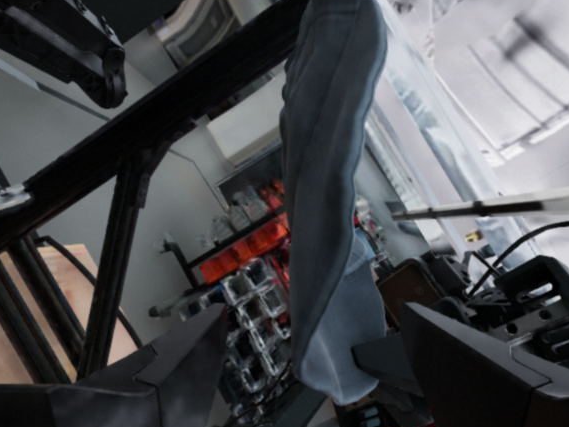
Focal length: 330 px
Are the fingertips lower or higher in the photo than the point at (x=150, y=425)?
higher
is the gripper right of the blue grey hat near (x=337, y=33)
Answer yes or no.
no
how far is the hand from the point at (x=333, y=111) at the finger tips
74 millimetres
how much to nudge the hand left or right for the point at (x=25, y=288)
325 millimetres to the left
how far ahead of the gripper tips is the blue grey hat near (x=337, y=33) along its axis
57 millimetres
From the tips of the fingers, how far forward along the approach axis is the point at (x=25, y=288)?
272 millimetres
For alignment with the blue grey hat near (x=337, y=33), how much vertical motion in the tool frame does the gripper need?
98 millimetres up
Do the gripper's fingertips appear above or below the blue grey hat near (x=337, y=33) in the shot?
below
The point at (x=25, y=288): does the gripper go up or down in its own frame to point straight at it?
down
